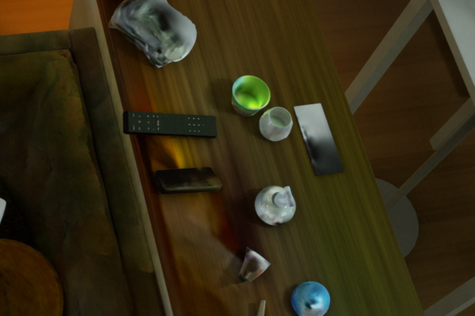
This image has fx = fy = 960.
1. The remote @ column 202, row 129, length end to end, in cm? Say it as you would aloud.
Eighteen centimetres
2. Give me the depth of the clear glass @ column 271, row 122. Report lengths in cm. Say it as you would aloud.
One hundred eighty centimetres
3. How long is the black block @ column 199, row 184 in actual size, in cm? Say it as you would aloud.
Twelve centimetres
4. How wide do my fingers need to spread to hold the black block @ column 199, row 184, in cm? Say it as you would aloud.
Five centimetres
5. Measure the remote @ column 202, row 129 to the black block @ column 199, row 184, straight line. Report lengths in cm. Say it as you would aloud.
Twelve centimetres
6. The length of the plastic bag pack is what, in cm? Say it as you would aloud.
Sixteen centimetres
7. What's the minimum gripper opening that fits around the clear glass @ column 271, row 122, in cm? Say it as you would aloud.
Six centimetres
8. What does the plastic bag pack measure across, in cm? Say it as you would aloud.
Ten centimetres
